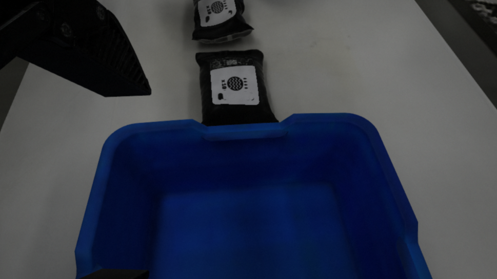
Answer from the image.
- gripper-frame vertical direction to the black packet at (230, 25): Up.
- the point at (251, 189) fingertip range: 16.5 cm.
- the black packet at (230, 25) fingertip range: 34.7 cm.
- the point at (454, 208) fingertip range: 31.1 cm.
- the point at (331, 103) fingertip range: 30.0 cm.
